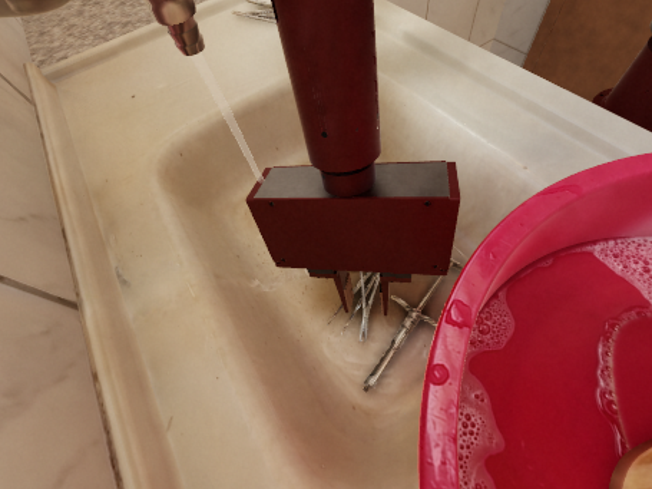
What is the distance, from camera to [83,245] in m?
0.288

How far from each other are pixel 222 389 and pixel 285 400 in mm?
51

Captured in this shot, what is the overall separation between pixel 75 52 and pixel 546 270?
725 millimetres

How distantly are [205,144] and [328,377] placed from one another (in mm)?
325

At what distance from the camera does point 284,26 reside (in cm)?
13.6

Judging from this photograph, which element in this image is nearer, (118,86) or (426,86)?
(426,86)

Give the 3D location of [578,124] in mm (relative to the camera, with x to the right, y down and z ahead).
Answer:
(250, -119, 288)

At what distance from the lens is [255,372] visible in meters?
0.241

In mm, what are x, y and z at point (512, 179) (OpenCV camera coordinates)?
(188, -65, 296)

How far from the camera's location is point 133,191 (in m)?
0.347

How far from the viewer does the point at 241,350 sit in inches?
9.78

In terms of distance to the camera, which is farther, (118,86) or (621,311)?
(118,86)

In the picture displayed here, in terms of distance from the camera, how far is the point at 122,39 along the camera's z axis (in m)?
0.505

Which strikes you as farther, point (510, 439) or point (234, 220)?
point (234, 220)

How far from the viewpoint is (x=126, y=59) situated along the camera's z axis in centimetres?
50.0

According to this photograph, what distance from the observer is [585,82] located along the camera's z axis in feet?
4.639

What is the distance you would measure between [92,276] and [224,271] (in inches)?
4.29
